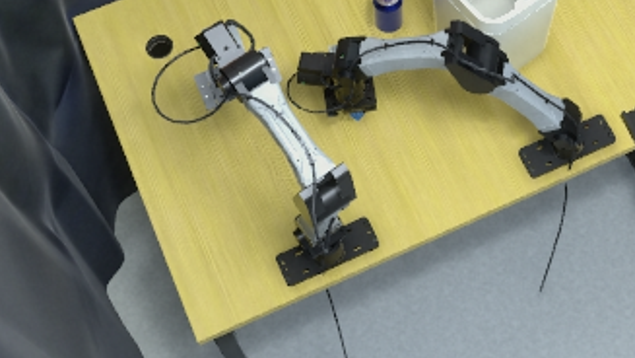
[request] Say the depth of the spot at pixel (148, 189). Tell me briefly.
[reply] Somewhere near 2.51 m.
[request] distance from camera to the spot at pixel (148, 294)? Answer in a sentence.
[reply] I'd estimate 3.21 m.
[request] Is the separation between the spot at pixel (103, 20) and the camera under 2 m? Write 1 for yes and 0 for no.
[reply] 0
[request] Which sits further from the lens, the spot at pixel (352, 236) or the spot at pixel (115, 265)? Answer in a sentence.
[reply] The spot at pixel (115, 265) is further away.
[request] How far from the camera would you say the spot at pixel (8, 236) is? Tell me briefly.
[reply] Maybe 2.13 m.
